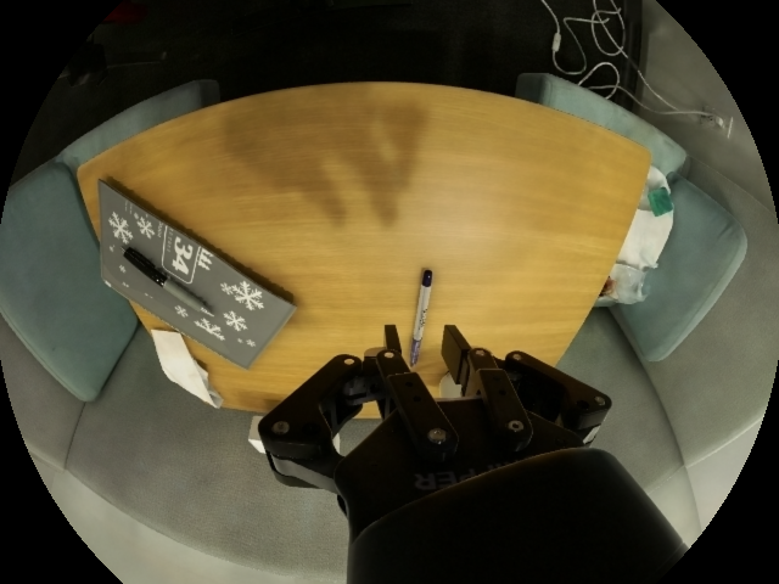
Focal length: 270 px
Verify: TCP axis passes within 5 centimeters of pixel (314, 315). True or false?
Answer:
False
Does pixel (618, 184) lie left or right of the jaws?
Answer:
right
how far r the fingers from the white pen at (416, 332)
Report lengths in cm. Leave out the unit.
Answer:
12.3
Left or right of the gripper: the white napkin at (175, 347)?
Answer:
left
Compute the lateral displacement of pixel (325, 223) from the center of the fingertips. Report lengths in cm. Leave out the unit. Positive means right.
Answer:
-6.7
